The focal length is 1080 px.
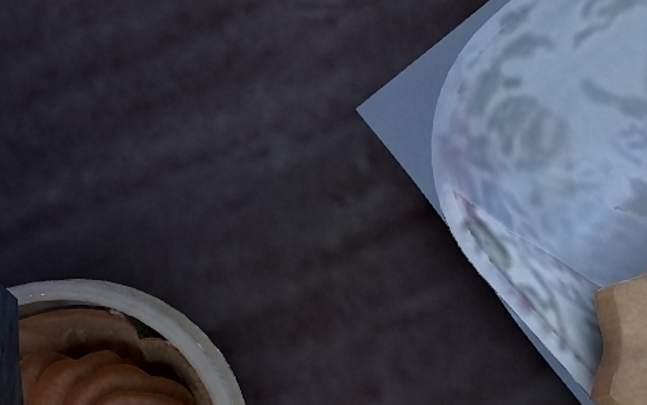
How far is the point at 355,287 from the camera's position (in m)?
0.189

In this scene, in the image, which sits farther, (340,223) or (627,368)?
(340,223)

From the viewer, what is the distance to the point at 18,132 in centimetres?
18.9

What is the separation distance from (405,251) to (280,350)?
2.8 cm

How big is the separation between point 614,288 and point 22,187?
0.333 ft

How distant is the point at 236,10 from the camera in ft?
0.638

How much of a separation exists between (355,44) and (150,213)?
0.156 ft

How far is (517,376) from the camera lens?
189 millimetres

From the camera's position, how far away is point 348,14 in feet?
0.642

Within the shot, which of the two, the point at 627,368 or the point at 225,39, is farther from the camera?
the point at 225,39

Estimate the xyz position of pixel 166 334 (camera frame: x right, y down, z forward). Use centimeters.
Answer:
(-1.9, 1.6, 13.0)

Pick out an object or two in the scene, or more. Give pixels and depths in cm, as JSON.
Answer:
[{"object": "floral tray", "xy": [553, 316], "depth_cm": 17.7}, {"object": "beige cookie box", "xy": [174, 323], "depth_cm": 13.1}]

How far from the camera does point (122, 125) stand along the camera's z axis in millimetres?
190

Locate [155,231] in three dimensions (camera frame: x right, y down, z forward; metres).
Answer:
(-0.030, 0.005, 0.188)

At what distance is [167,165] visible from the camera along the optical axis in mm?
190

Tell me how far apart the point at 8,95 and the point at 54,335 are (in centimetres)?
5.2

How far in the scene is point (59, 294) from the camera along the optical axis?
13.0cm

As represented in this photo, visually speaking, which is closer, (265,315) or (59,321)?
(59,321)
